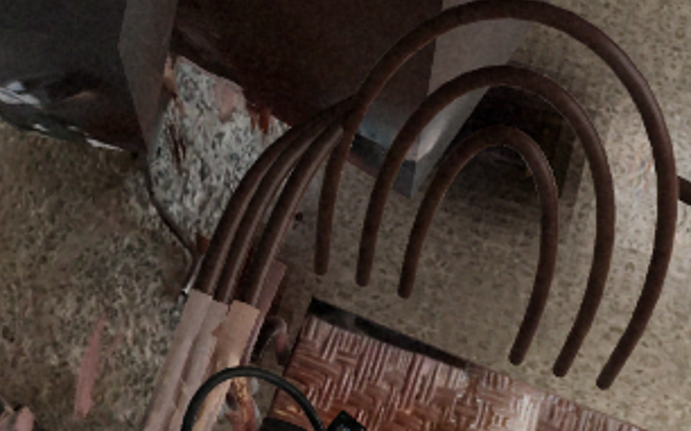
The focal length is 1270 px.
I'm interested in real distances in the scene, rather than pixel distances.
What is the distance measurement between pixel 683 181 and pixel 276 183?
0.38 metres

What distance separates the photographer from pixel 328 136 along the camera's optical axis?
118.9 centimetres

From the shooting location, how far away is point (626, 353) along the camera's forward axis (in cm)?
131.3

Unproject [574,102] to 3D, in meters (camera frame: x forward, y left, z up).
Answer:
(1.078, -0.195, 0.096)

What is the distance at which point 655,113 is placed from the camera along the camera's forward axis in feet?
3.40

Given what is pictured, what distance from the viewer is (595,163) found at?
43.51 inches

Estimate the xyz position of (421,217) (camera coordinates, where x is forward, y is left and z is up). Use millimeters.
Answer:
(1286, -77, -2)

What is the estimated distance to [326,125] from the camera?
3.918ft

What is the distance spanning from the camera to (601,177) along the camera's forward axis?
111.4cm

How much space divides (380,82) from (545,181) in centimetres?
17.6

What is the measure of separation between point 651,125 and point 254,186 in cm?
36.3

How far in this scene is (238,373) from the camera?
1.08m

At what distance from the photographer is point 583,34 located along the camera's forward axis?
39.59 inches

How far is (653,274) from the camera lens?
1181 millimetres

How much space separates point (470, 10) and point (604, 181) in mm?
205

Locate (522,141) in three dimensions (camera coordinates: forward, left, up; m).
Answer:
(1.139, -0.159, 0.067)
